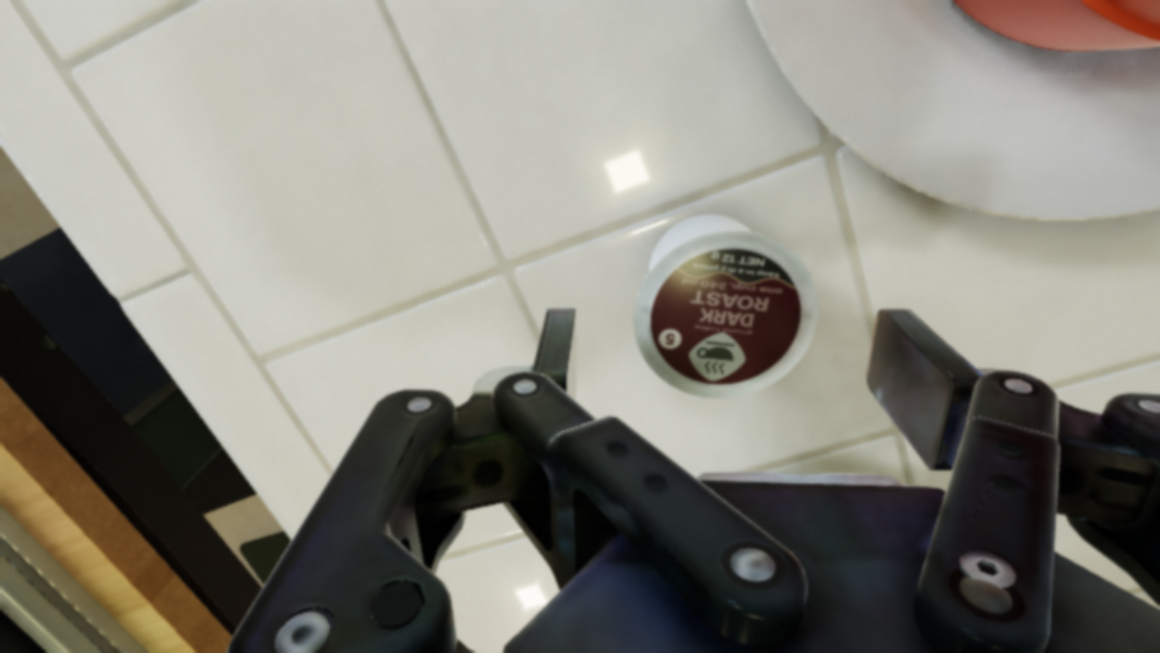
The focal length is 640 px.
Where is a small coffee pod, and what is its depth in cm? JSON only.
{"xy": [740, 289], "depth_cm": 17.2}
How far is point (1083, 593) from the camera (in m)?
0.077
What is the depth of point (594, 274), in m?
0.222
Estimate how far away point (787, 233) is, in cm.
21.2
